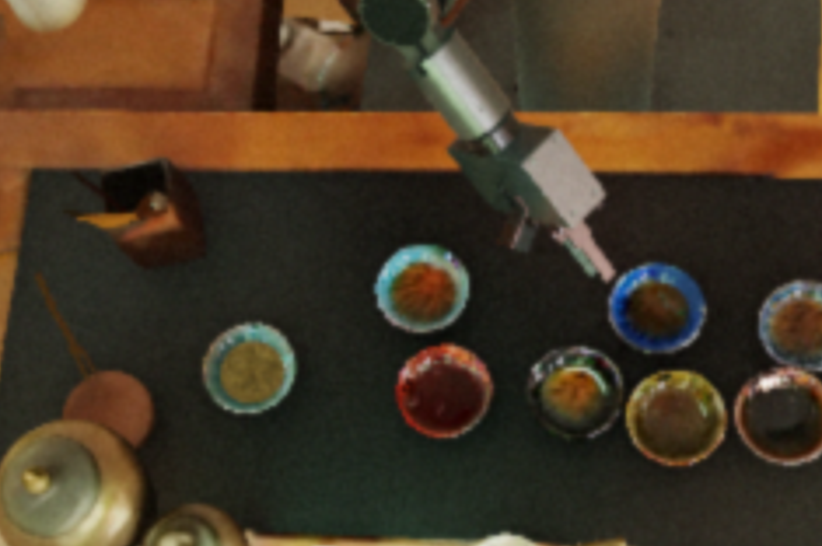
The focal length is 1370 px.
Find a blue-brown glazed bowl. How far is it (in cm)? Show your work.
Position in the image: (792, 316)
Edges: (808, 280), (808, 370)
Size in pixels = 370 - 280 = 90 px
Physical size: about 8.2 cm
Distance = focal length * physical size / size in pixels = 1370 * 8.2 / 90 = 124.8 cm
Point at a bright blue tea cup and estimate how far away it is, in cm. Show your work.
Position in the image: (666, 309)
Edges: (626, 276), (688, 338)
Size in pixels = sqrt((688 - 626)^2 + (338 - 276)^2) = 88 px
Physical size: about 8.0 cm
Distance = focal length * physical size / size in pixels = 1370 * 8.0 / 88 = 124.5 cm
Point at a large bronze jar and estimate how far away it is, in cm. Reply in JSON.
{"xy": [131, 481], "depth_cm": 114.1}
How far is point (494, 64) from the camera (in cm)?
175.3
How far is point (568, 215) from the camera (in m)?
1.11
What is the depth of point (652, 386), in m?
1.22
